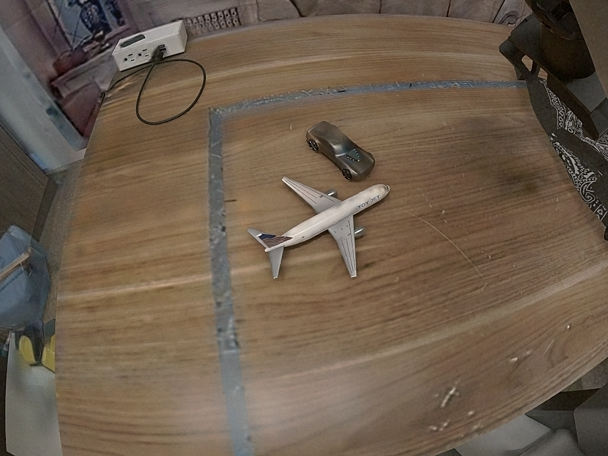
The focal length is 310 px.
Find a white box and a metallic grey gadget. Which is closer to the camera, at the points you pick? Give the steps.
White box: pixel (123, 56), depth ~ 45.7 cm
Metallic grey gadget: pixel (348, 157), depth ~ 34.1 cm
Depths: 34.1 < 45.7
Closer to the camera: metallic grey gadget
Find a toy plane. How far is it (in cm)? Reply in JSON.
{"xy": [337, 219], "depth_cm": 30.2}
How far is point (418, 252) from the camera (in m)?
0.306
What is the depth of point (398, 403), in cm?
23.9
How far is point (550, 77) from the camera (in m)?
0.189
